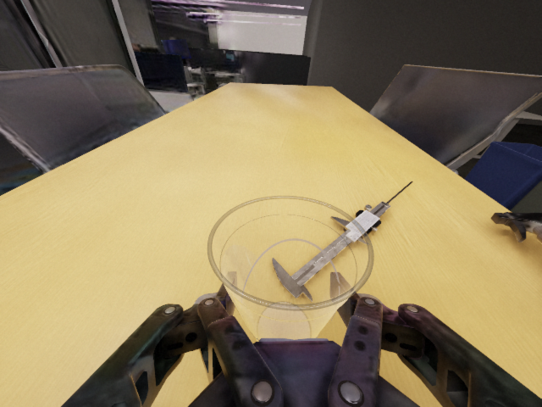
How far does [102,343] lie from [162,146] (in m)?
0.448

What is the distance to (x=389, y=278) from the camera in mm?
229

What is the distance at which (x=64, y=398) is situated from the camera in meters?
0.137

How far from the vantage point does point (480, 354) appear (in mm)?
69

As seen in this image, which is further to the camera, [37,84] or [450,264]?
[37,84]

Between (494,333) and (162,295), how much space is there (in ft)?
1.136

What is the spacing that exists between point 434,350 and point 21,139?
0.683m

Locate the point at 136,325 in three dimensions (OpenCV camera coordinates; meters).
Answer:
(-0.127, 0.115, 0.175)

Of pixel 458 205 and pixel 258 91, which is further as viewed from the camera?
pixel 258 91

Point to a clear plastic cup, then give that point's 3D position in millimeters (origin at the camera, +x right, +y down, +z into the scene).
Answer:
(310,248), at (33, 37, 154)

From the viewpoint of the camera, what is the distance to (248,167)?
428mm

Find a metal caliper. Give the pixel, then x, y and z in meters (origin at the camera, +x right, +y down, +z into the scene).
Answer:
(371, 219), at (0.158, 0.025, 0.291)

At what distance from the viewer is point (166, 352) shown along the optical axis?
0.090m

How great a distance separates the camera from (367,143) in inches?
23.60

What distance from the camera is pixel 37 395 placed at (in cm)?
13.7

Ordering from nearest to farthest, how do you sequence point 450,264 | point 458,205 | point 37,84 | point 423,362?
point 423,362, point 450,264, point 458,205, point 37,84

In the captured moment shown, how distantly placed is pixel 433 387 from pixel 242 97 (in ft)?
4.089

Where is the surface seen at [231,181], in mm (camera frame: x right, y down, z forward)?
(-80, -44, 377)

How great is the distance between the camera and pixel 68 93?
19.74 inches
